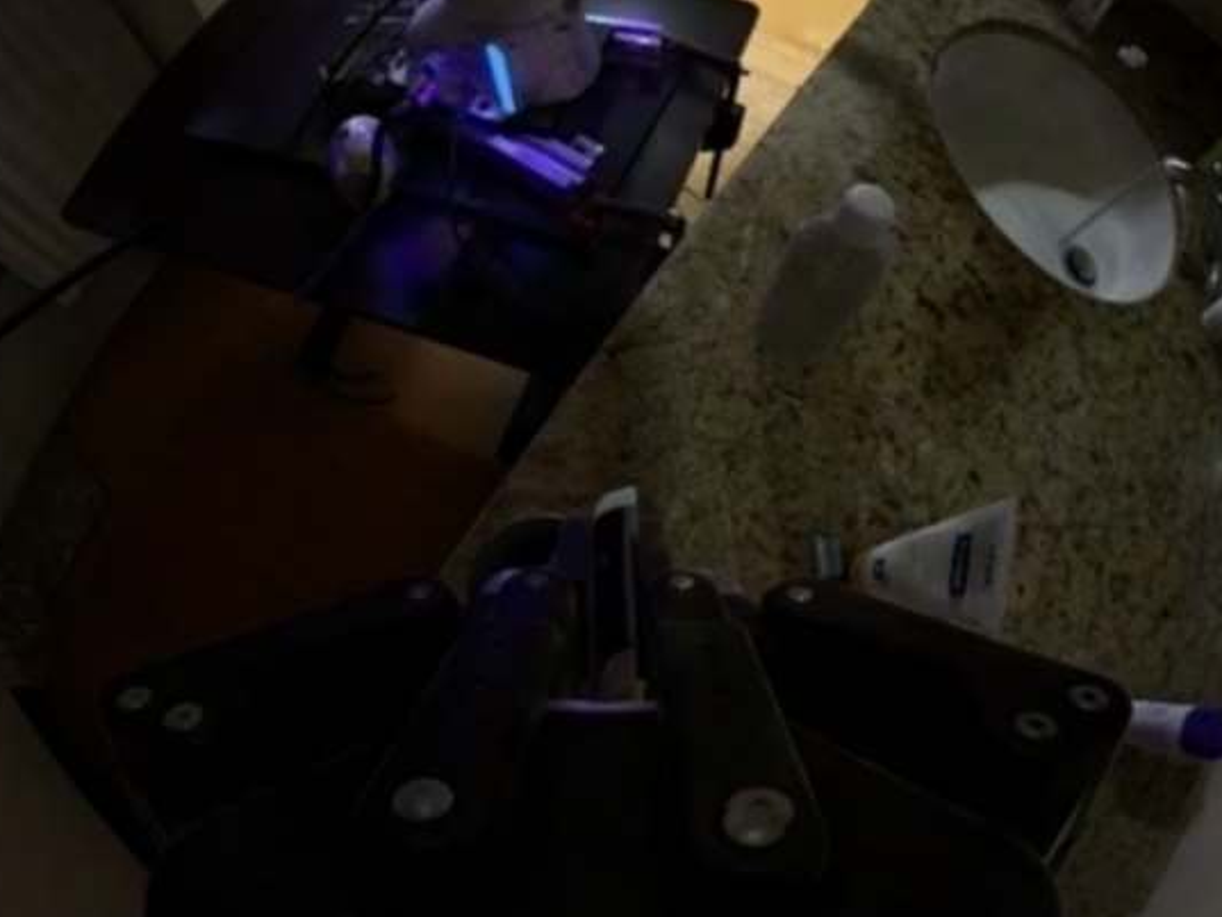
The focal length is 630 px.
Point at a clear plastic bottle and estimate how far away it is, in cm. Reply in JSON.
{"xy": [797, 290], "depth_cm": 33.8}
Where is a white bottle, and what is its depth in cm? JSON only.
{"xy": [1168, 722], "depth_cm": 29.2}
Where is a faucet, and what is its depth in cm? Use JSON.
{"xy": [1218, 274], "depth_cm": 44.5}
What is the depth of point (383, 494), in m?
1.272
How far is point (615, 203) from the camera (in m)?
0.569
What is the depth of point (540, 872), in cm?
4.3
